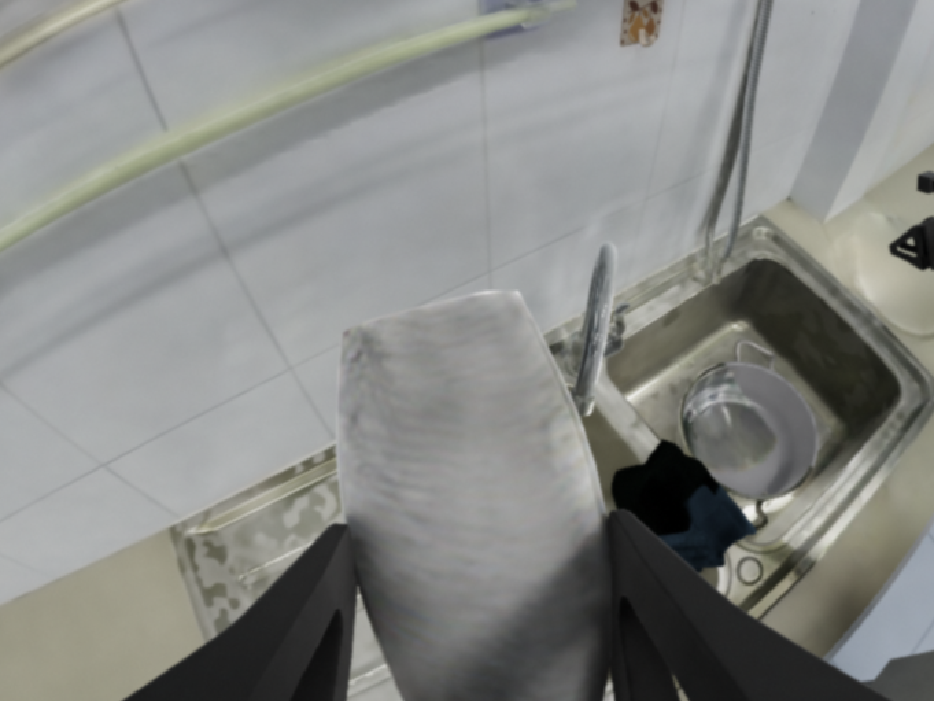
Operator: Estimate the distance from the fingertips to the chrome tap spout at pixel (598,305). (in centimeters) Just the number.
Robot: 39
Operator: Estimate the distance from the fingertips to the yellow towel rail at pixel (506,13). (in centimeters) Just the number.
Robot: 38
